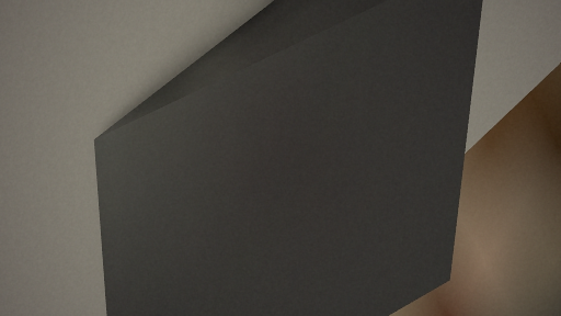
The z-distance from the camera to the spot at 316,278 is 1.254 m.
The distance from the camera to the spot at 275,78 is 1.100 m.
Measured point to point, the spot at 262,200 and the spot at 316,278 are 0.113 m apart.
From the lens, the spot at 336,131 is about 1.171 m away.
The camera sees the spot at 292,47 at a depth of 1.093 m.
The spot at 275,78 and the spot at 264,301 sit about 0.195 m from each other.
